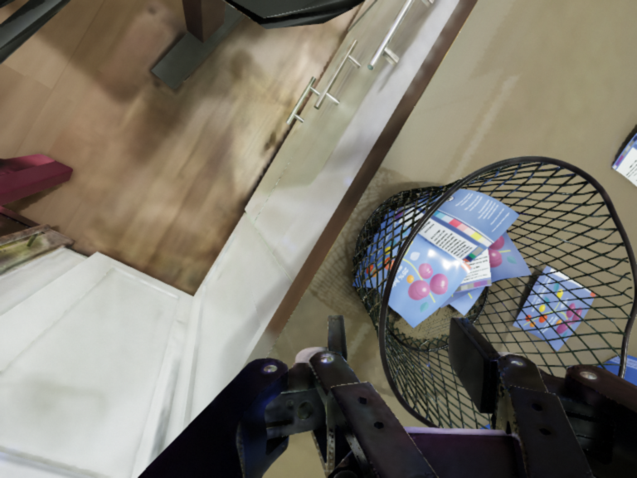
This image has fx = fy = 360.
Determine whether the maroon step stool at (41, 176) or the waste basket at (383, 350) is closer to the camera.
the waste basket
Determine whether the surface at (401, 52) or the surface at (23, 263) is closer to the camera.
the surface at (401, 52)
Determine whether the surface at (226, 26) or the surface at (580, 68) is closer to the camera.
the surface at (580, 68)
Determine whether the surface at (153, 136) or the packet at (483, 277) is closer to the camera.
the packet at (483, 277)
Is the surface at (159, 171) less than 20 in from the camera? Return a boolean.
false
For this image, is the surface at (154, 84) less than 80 in away from the camera? Return a boolean.
true
How far is the maroon step stool at (41, 176) located from the packet at (483, 277)?
about 40.6 in
